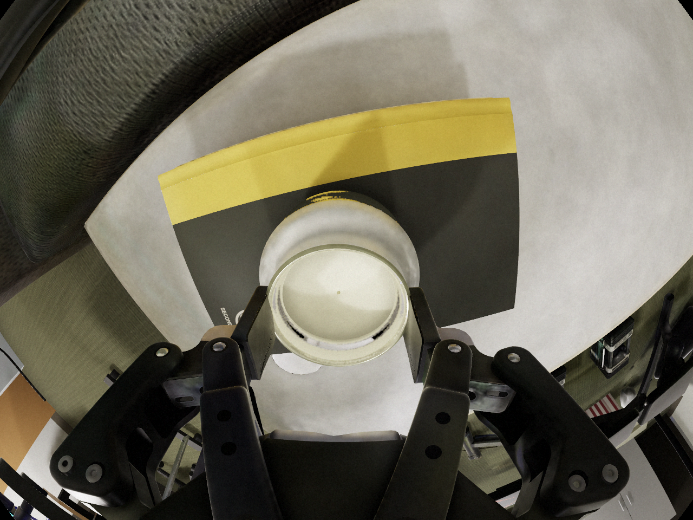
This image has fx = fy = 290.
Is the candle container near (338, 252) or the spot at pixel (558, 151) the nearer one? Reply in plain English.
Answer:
In the comparison between the candle container near (338, 252) and the spot at pixel (558, 151), the closer to the camera is the candle container near (338, 252).
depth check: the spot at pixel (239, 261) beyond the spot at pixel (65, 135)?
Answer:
no
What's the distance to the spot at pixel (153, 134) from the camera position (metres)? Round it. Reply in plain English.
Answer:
From the look of it, the spot at pixel (153, 134) is 0.36 meters from the camera.
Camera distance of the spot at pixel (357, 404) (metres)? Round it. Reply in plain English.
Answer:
The spot at pixel (357, 404) has a depth from the camera of 0.38 meters.
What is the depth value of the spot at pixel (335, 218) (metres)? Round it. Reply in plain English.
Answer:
The camera sees the spot at pixel (335, 218) at a depth of 0.12 meters.
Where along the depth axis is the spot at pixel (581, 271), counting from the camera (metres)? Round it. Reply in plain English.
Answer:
Seen from the camera, the spot at pixel (581, 271) lies at a depth of 0.29 meters.
